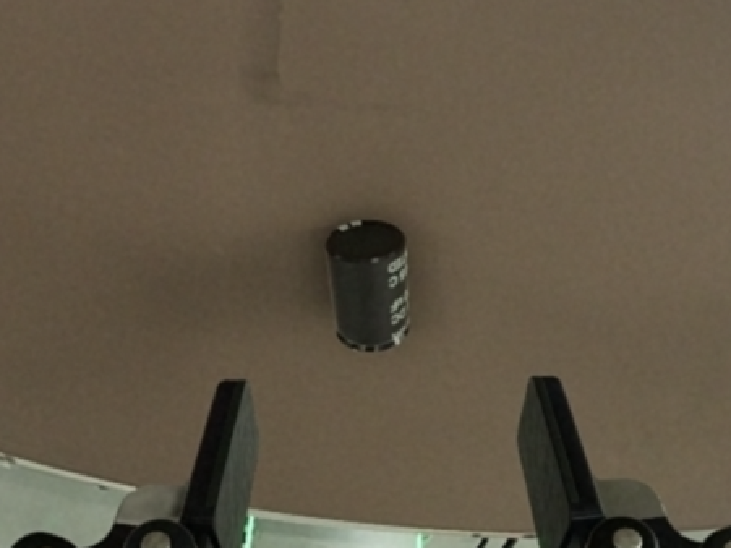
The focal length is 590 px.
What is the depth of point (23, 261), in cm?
24.8
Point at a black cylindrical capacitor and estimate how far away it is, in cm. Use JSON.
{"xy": [367, 310], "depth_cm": 21.9}
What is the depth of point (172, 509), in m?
0.093
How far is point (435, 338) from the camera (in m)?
0.267
